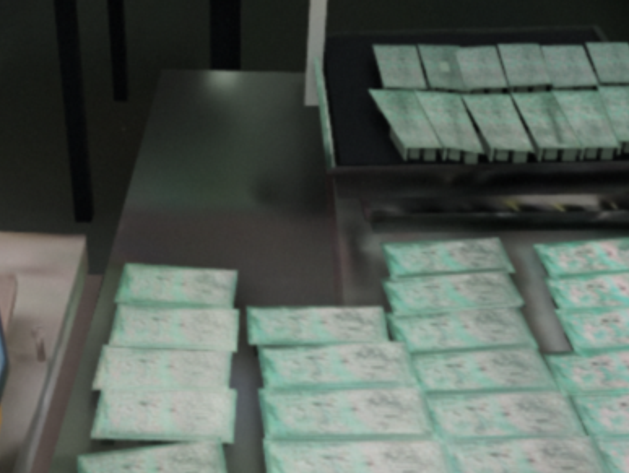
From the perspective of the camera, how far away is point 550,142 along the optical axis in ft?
3.905

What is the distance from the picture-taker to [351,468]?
0.880 meters

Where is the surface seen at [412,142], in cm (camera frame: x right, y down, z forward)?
(11.2, -11.0, 118.6)

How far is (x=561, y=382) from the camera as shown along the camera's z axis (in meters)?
0.992

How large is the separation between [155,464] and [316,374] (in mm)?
181

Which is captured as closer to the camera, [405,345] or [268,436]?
[268,436]

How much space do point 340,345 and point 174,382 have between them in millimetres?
167

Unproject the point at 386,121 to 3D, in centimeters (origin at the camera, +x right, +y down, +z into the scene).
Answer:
(8.9, -14.4, 127.4)

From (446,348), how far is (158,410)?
29.5cm

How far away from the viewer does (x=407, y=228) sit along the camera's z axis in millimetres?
1206

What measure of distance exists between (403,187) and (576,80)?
28.9 cm

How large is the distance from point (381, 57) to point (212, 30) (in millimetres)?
854

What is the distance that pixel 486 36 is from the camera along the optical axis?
1480 millimetres

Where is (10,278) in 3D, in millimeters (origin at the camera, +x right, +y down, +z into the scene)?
(-302, 43, 986)

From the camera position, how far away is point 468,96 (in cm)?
128.4

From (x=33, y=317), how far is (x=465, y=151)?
1.716 feet

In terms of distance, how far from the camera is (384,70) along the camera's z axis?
4.376 ft

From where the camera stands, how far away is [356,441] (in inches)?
35.66

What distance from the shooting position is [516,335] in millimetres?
1047
